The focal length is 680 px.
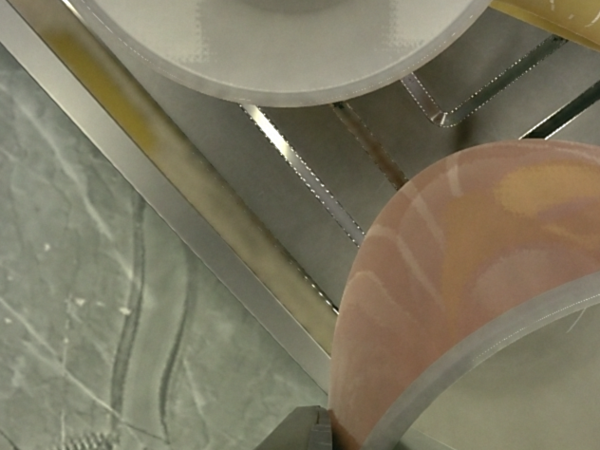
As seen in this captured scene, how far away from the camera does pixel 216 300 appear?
243mm

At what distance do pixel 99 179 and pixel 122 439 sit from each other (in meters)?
0.103

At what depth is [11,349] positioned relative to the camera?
25.0 cm

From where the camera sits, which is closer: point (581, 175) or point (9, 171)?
point (581, 175)

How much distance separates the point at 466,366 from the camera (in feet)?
0.220

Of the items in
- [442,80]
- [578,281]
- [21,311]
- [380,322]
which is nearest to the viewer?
[578,281]

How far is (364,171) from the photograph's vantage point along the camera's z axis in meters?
0.223

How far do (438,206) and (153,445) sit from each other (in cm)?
19.7

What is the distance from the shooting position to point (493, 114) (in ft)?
0.712

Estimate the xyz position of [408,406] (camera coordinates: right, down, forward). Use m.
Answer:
(0.011, 0.018, 0.069)

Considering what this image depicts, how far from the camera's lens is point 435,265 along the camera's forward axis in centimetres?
8.7

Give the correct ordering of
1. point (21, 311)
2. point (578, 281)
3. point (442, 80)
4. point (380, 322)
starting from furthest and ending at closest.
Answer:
1. point (21, 311)
2. point (442, 80)
3. point (380, 322)
4. point (578, 281)

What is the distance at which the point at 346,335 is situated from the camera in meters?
0.103

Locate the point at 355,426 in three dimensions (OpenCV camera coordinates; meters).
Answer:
(0.006, 0.023, 0.077)

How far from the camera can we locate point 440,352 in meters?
0.069

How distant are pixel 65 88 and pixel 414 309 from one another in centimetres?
15.7

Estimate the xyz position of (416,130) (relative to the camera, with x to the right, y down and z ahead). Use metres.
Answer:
(0.037, -0.030, 0.219)

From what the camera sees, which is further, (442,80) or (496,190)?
(442,80)

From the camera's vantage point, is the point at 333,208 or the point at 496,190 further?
the point at 333,208

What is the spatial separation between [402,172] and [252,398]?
0.102 metres

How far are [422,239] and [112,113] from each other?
137 millimetres

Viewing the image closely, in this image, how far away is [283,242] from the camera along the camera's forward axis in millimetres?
233

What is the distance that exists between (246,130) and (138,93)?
0.036 metres
